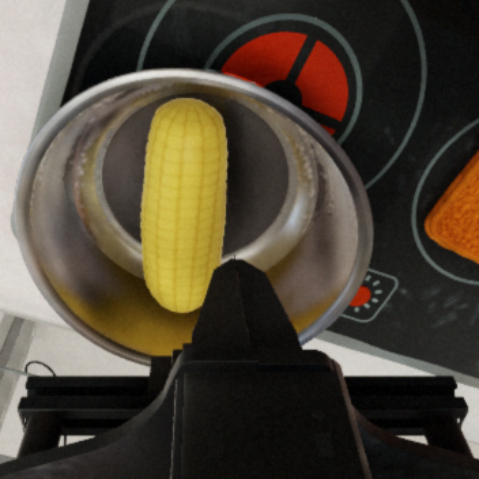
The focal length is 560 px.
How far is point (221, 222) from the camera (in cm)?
20.7
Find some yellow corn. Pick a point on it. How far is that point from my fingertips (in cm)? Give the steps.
Where the fingertips would meet: at (231, 288), depth ≈ 16.5 cm
Yellow corn: at (189, 218), depth ≈ 19.5 cm
Forward = object depth − fingertip depth = 19.5 − 16.5 = 3.0 cm
Right of the fingertips ≈ -1.3 cm
Down from the fingertips ≈ -2.2 cm
Total distance = √(forward² + right² + down²) = √(3.0² + (-1.3)² + (-2.2)²) = 3.9 cm
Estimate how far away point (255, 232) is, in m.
0.238
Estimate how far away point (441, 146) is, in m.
0.218
